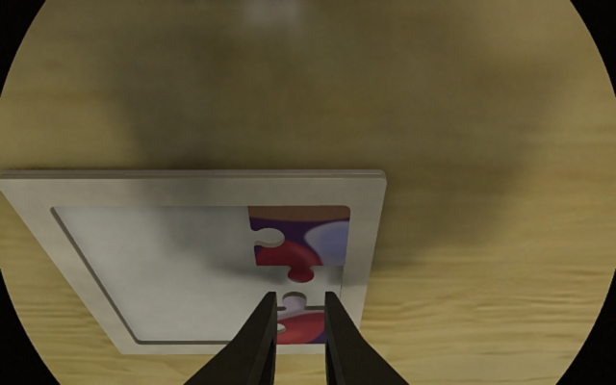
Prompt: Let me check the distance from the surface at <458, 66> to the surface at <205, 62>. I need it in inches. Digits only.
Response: 2.3

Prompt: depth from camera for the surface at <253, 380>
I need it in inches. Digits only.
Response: 3.4

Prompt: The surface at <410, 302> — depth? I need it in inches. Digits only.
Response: 6.2

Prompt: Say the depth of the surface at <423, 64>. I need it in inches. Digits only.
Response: 3.5

